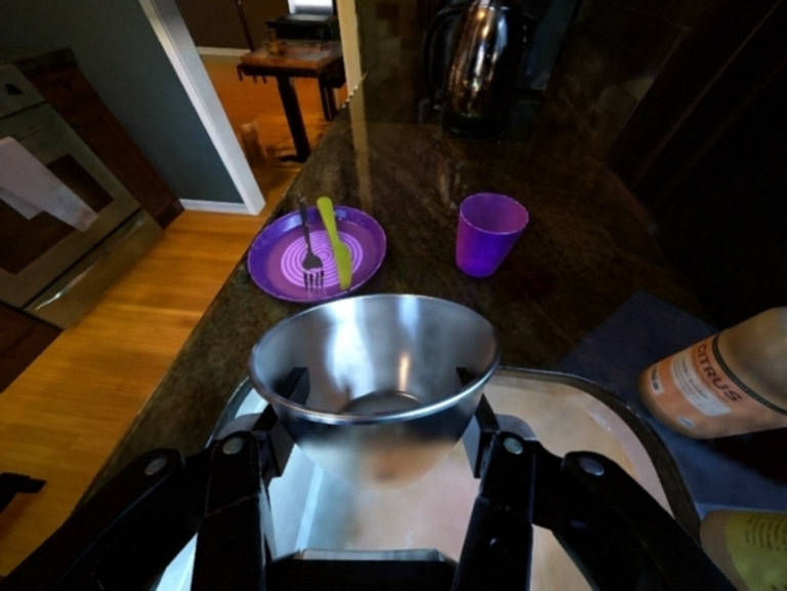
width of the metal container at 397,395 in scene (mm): 88
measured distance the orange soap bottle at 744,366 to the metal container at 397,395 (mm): 238
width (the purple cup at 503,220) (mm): 70
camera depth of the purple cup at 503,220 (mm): 331
